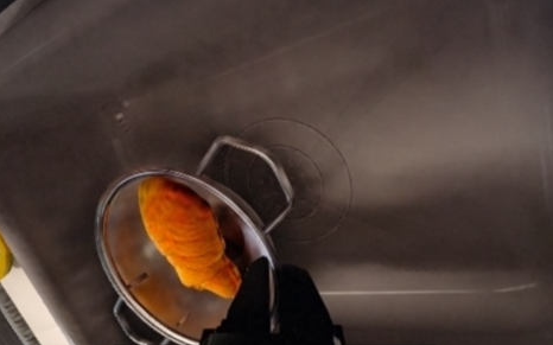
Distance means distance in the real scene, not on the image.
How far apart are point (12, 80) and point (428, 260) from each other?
7.14 inches

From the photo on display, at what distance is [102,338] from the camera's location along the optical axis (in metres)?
0.17

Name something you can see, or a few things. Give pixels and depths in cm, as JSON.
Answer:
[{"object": "orange-yellow toy", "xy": [184, 238], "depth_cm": 12.3}]

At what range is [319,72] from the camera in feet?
0.42

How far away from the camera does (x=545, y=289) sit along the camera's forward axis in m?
0.12

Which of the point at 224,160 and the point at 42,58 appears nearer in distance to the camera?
the point at 42,58

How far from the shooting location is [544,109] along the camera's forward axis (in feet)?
0.33

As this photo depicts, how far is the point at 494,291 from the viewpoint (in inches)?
5.25

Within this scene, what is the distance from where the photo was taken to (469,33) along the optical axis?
105 millimetres

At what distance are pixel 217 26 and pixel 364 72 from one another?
0.06 meters

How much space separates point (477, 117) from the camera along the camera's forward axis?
4.45 inches

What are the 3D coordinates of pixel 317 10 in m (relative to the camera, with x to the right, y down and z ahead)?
(0.015, -0.061, 0.118)

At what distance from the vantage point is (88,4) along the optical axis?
85 millimetres

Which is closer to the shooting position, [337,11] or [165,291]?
[337,11]

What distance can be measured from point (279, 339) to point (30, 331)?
0.22m

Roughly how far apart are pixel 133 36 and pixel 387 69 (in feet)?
0.30

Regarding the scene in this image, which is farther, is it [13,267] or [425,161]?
[13,267]

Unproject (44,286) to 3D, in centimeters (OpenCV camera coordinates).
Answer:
(-11.4, 5.6, 15.8)
